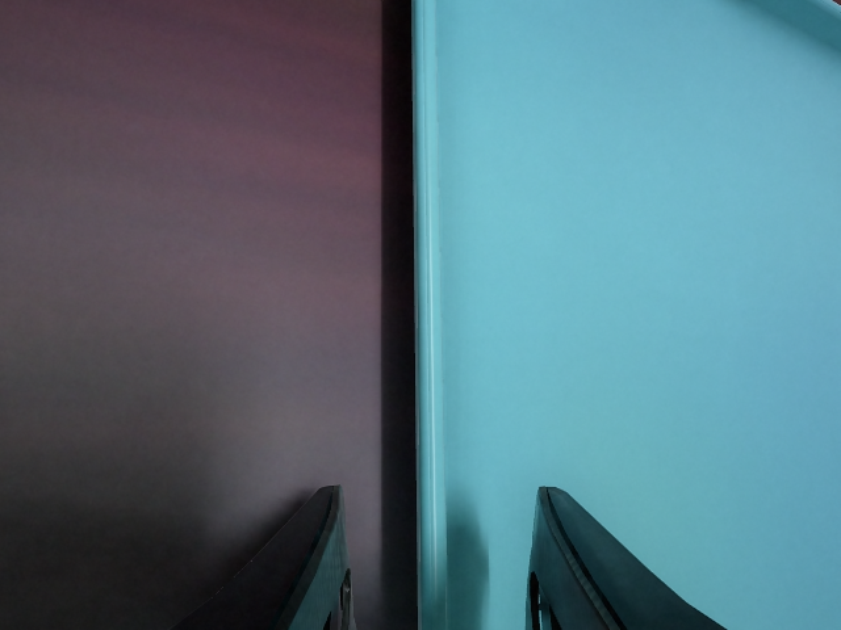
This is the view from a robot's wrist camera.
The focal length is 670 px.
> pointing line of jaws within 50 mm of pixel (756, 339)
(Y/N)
N
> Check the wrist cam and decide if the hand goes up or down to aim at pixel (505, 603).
down
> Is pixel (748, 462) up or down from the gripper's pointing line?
down
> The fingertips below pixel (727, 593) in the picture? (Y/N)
N
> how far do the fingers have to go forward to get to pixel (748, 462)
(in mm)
55
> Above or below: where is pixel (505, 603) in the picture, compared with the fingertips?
below
